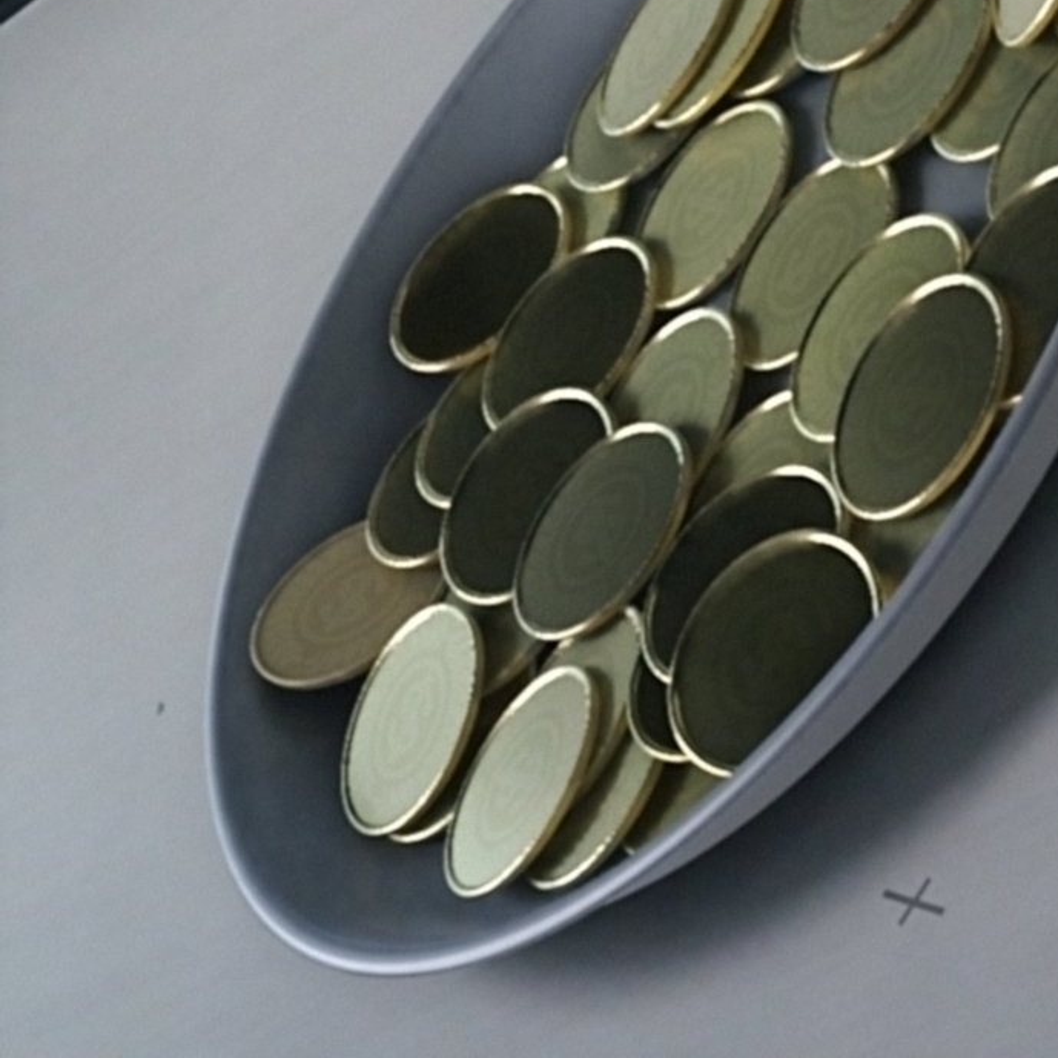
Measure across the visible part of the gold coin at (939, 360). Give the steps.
Real span ≈ 3.3 cm
Edge pixels: (862, 515), (981, 277)
Span in the image = √((981 − 862)² + (515 − 277)²) = 266 px
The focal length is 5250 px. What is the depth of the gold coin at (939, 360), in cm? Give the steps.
Distance from the camera = focal length × real span / span in the image = 5250 × 3.3 / 266 = 65.1 cm
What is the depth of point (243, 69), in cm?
91.5
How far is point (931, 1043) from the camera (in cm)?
60.4
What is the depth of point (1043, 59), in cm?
69.0
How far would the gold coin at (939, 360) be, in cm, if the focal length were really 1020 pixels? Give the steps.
Distance from the camera = focal length × real span / span in the image = 1020 × 3.3 / 266 = 12.7 cm
